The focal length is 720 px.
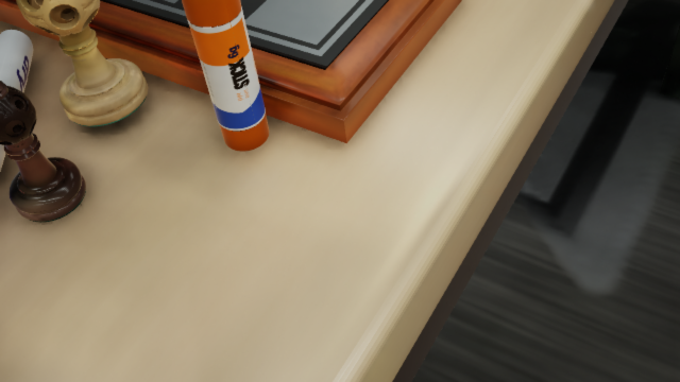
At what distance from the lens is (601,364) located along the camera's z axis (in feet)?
4.194

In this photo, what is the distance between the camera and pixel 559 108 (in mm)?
445

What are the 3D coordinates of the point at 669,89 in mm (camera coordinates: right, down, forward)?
(776, -239, 1701)

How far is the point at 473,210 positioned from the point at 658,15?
188.3 centimetres

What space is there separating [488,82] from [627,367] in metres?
1.115

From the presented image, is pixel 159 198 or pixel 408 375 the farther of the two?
pixel 408 375

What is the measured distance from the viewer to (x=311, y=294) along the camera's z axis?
0.246m

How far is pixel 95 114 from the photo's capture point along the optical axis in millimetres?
299

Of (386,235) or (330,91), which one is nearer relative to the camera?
(386,235)

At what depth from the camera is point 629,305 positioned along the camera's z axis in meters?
1.352

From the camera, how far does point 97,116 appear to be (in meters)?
0.301

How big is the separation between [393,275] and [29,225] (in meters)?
0.143

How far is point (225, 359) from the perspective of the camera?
9.14 inches

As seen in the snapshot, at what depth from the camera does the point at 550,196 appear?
5.073 ft

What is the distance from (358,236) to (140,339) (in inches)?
3.25

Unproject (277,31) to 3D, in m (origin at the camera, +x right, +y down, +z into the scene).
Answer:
(-0.027, -0.070, 0.315)

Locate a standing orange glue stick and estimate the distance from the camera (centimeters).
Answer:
[221, 74], 26.6 centimeters

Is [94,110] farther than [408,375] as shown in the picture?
No
